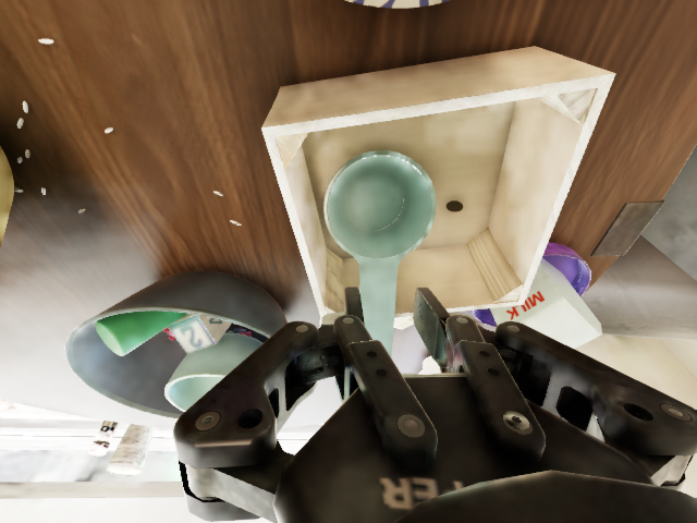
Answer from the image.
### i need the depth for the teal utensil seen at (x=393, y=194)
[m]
0.200

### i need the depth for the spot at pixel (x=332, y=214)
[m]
0.188

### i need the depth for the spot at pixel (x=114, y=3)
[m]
0.141

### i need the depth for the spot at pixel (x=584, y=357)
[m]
0.104

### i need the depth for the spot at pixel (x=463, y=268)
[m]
0.223

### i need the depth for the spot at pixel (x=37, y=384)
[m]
0.375

